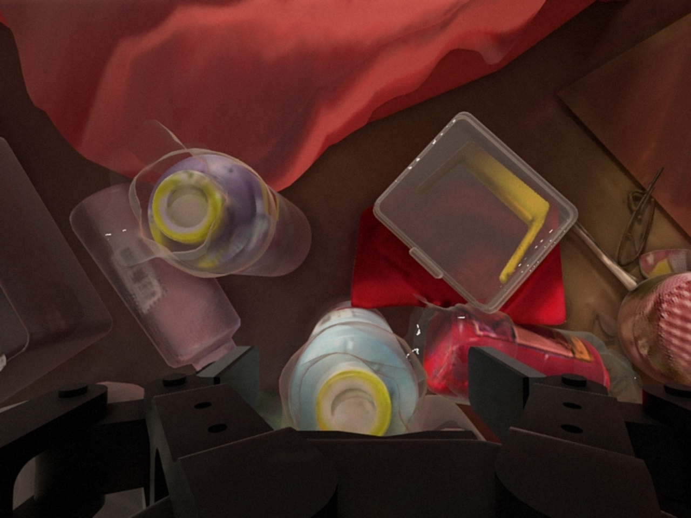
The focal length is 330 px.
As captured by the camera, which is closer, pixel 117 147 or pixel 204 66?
pixel 204 66

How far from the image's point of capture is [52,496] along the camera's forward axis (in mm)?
64

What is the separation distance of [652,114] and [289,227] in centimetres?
26.6

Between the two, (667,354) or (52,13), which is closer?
(52,13)

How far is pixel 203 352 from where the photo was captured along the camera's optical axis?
0.196 meters

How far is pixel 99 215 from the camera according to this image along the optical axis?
7.36 inches

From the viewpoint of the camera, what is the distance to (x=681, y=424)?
0.064m

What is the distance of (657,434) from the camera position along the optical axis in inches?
2.62

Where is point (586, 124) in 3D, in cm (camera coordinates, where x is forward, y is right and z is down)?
(23.5, 16.9, -9.5)

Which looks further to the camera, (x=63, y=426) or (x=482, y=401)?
(x=482, y=401)

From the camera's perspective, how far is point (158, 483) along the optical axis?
0.052 metres

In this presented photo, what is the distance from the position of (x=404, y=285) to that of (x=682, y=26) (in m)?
0.275

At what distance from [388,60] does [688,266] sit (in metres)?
0.243

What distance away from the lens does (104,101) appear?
159 millimetres

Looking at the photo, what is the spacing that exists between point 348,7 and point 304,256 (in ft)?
0.455

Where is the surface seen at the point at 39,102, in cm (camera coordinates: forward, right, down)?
(16.8, -15.3, -7.8)

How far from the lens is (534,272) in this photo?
199 millimetres
